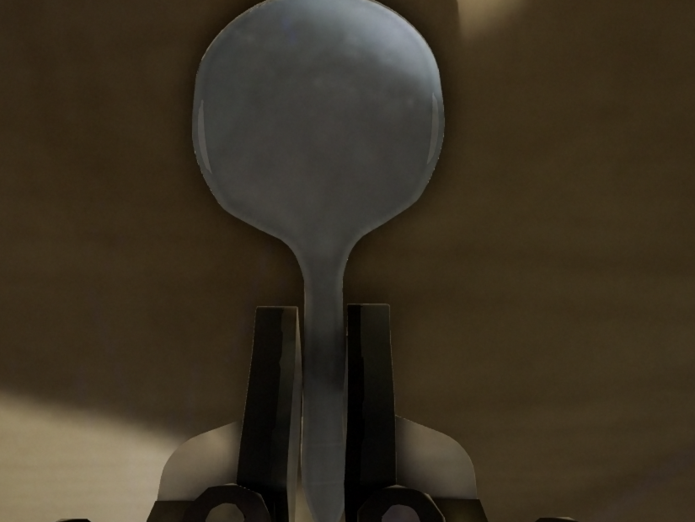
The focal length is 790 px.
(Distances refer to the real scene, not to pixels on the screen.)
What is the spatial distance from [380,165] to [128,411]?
92 millimetres

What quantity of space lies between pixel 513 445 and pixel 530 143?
84mm

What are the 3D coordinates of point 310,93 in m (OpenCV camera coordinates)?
(-0.005, -0.024, 0.113)

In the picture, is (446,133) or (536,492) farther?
(536,492)

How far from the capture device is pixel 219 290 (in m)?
0.15

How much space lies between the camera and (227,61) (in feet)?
0.34

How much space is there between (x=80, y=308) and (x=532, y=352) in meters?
0.09

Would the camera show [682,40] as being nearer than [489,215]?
Yes

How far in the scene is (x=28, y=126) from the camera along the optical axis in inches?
5.01

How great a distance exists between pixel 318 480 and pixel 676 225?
9.0 centimetres

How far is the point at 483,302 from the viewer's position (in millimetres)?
154

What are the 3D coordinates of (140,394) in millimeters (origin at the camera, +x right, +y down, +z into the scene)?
(-45, 29, 172)

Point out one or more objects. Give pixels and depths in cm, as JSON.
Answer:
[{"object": "spoon", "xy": [296, 147], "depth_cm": 11.8}]

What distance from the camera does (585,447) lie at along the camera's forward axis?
0.19 m

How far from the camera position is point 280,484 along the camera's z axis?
0.11 m

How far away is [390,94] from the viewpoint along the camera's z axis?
0.11 metres

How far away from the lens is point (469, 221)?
0.461ft

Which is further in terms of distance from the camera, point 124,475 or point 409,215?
point 124,475
